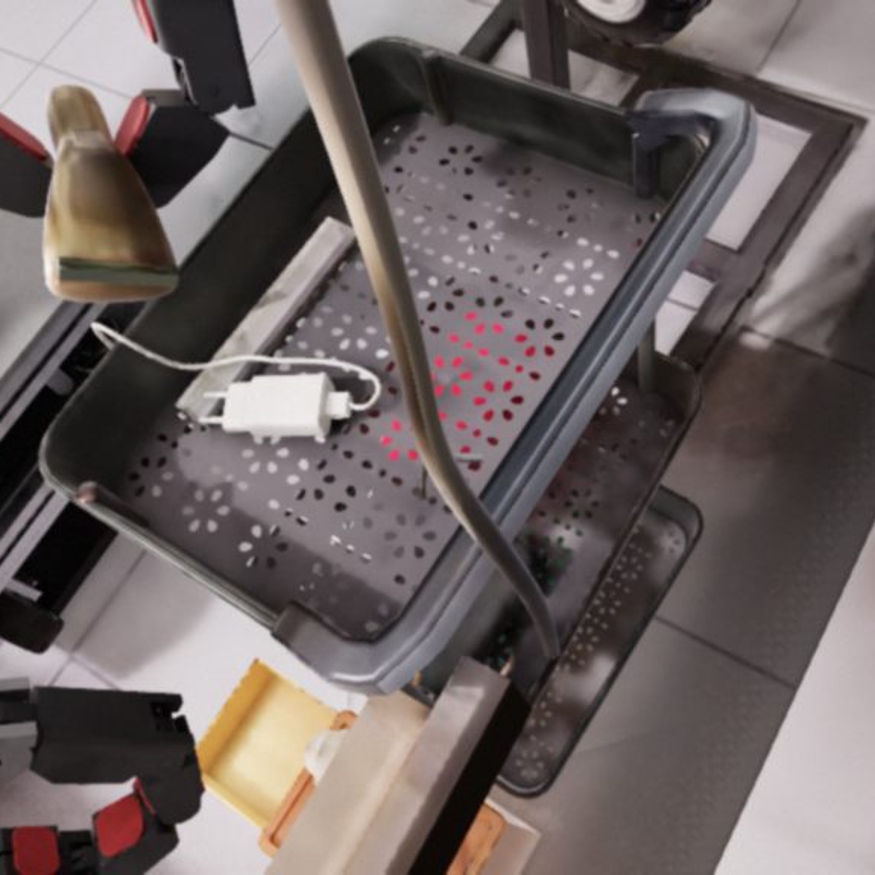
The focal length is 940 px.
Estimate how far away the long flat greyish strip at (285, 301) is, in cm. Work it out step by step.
Physical size: about 11.7 cm
Opposite edges: (242, 355), (347, 224)
Size in the image = sqrt((347 - 242)^2 + (355 - 224)^2) = 168 px
Distance = focal length * physical size / size in the image = 940 * 11.7 / 168 = 65.5 cm
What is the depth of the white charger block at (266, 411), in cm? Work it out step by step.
Physical size: about 3.8 cm
Opposite edges: (265, 375), (267, 435)
Size in the image = sqrt((267 - 265)^2 + (435 - 375)^2) = 60 px
Distance = focal length * physical size / size in the image = 940 * 3.8 / 60 = 59.5 cm
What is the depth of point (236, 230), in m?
0.61
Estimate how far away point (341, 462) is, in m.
0.57
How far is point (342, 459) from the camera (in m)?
0.57
